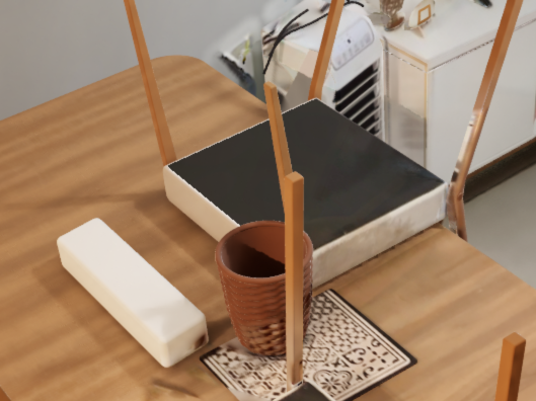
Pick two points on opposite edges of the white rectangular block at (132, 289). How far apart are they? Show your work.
Physical size ≈ 11.1 cm
Opposite edges: (110, 312), (153, 269)
Size in the image = sqrt((153 - 110)^2 + (312 - 269)^2) = 61 px
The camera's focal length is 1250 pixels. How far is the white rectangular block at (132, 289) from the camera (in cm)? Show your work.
Distance = focal length * physical size / size in the image = 1250 * 11.1 / 61 = 227.5 cm
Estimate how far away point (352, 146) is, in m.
2.476
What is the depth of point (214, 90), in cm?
283.6
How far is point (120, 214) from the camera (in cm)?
249.6
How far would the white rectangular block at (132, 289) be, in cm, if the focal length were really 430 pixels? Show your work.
Distance = focal length * physical size / size in the image = 430 * 11.1 / 61 = 78.2 cm
